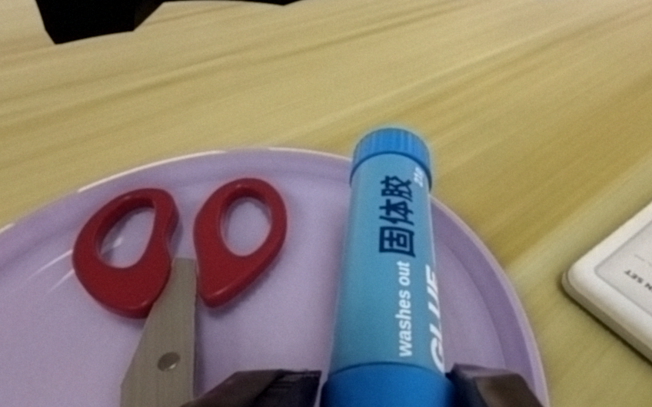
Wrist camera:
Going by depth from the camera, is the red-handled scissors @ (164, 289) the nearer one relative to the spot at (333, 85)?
Yes.
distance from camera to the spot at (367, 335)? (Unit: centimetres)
~7.0 cm.
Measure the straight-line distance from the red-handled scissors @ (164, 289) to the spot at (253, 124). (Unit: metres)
~0.130 m.
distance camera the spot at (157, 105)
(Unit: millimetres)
~267 mm.
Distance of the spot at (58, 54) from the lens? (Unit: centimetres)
~33.6 cm.
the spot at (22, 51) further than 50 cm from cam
No.
